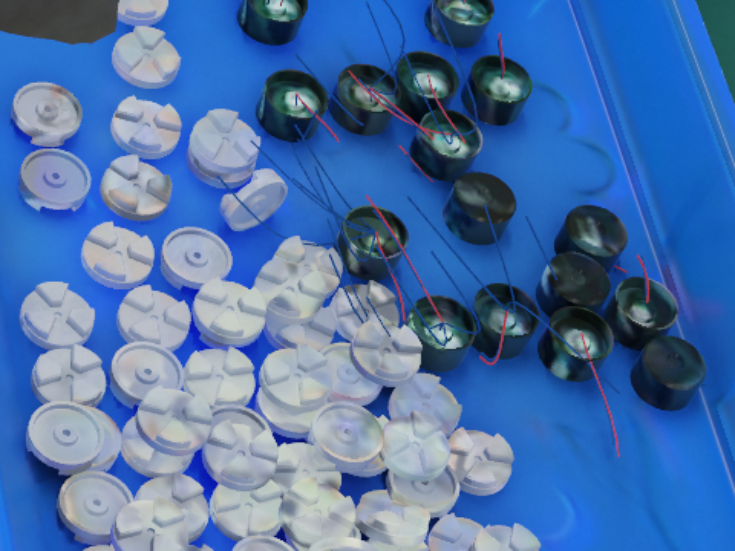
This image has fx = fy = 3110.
[request] What depth would a depth sensor at the camera report for the surface at [697, 274]? Tell me briefly.
[reply] 914 mm.
[request] What depth would a depth sensor at the camera report for the loose white cap at [205, 251]? Tell me briefly.
[reply] 871 mm.
[request] What depth would a depth sensor at the camera report for the surface at [141, 496]? Tell me briefly.
[reply] 809 mm.
[request] What depth would a depth sensor at the camera report for the dark open cylinder at [362, 219]? Tell me briefly.
[reply] 891 mm.
